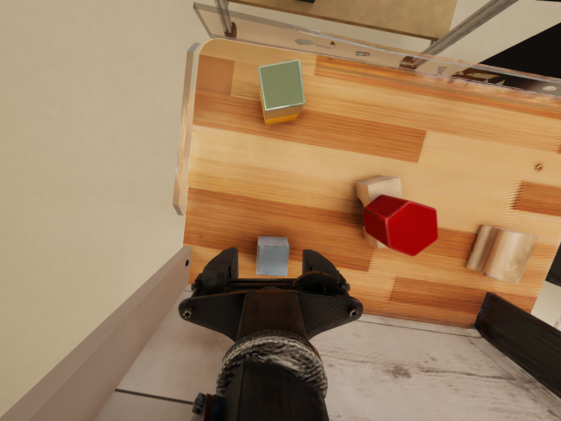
1. Calculate the distance from the natural wood block seen at (512, 255) to the blue block seen at (270, 259). Report lengths in cm. A rough figure will do. Digits only.
22
2. Calculate the distance from the red block seen at (398, 220) to the green block seen at (283, 89). Report lengths in cm. A rough figure will do. Digits only.
12
3. Calculate the distance from the natural wood arch seen at (363, 192) to the spot at pixel (437, 78). Report lengths in cm. A rough figure will do. Digits only.
13
4. Calculate the distance from the spot at pixel (554, 234) to the spot at pixel (230, 74). Report lengths in cm. A rough figure will do. Digits only.
37
5. Calculate the distance from the spot at pixel (300, 361) to the spot at pixel (464, 222). Report lengths in cm. A rough figure will do. Digits only.
25
6. Calculate the distance from the spot at pixel (210, 325) to the spot at pixel (509, 100). Report lengths in cm. A rough figure will do. Digits only.
32
7. How far does the natural wood arch seen at (363, 192) lie from the point of view of this shot? Report lengths in cm. A rough figure will do. Digits only.
22
8. From the camera, how far is the blue block seen at (270, 259)? Report lengths in cm. A rough figure will do. Digits only.
21
